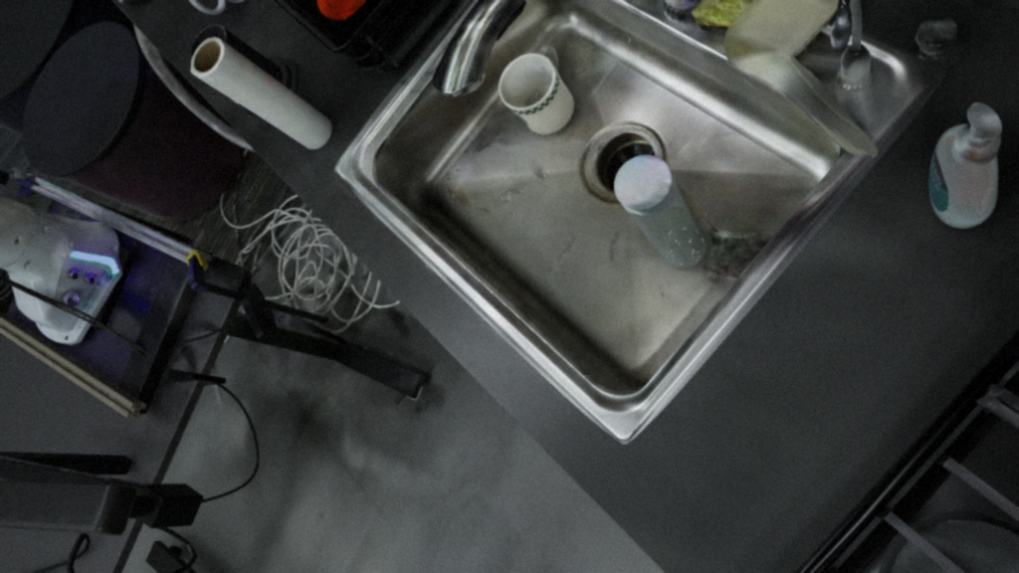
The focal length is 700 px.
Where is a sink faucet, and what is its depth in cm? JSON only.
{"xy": [472, 53], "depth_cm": 67.9}
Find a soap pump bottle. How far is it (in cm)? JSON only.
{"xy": [970, 156], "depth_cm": 53.3}
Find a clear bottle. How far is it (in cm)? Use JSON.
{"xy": [676, 229], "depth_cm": 73.8}
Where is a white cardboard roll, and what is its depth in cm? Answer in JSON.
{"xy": [244, 84], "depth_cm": 85.2}
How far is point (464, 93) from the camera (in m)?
0.700
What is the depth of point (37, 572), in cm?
118.8
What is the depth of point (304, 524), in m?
1.887
